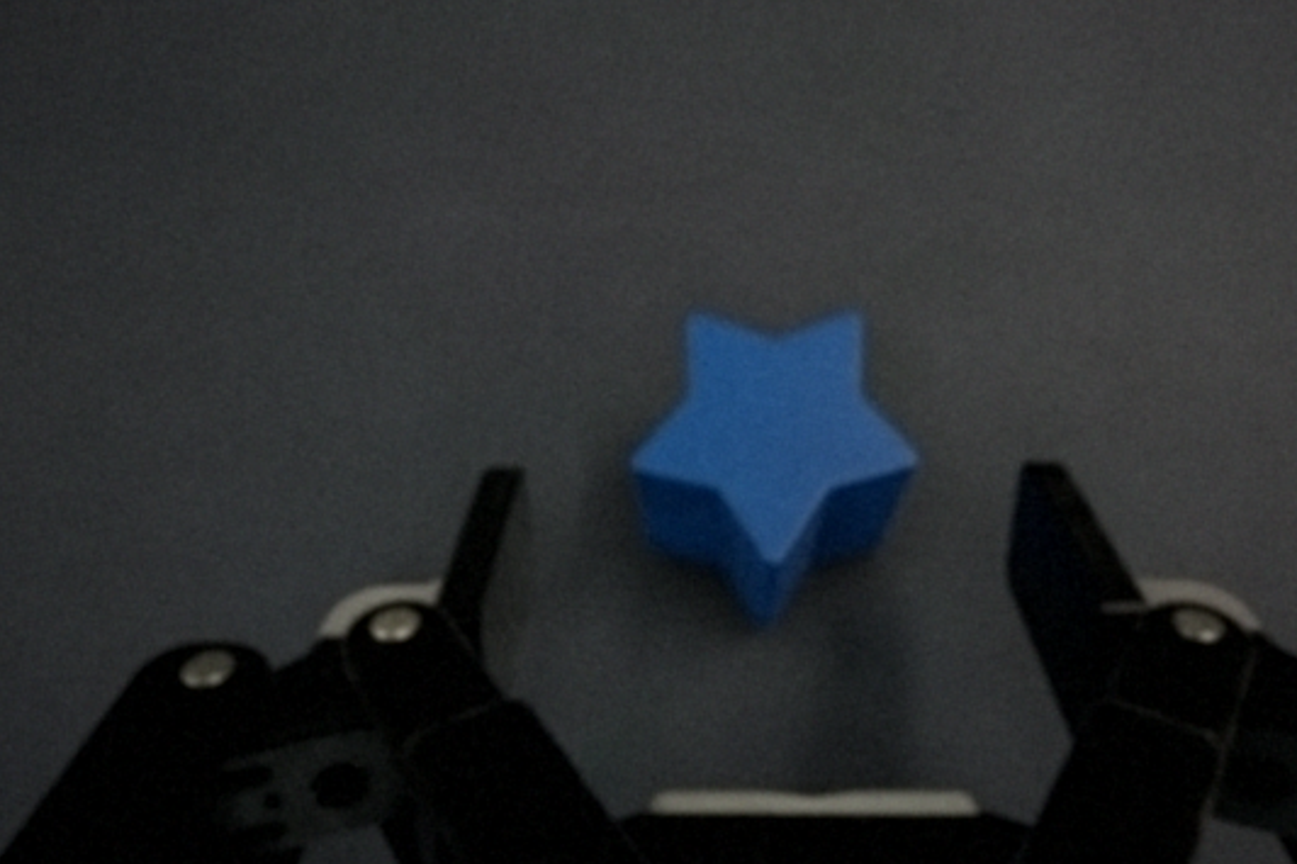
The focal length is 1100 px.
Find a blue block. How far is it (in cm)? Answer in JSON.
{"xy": [748, 439], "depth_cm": 16.6}
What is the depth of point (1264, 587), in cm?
19.8
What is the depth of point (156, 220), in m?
0.23
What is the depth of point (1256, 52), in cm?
24.8
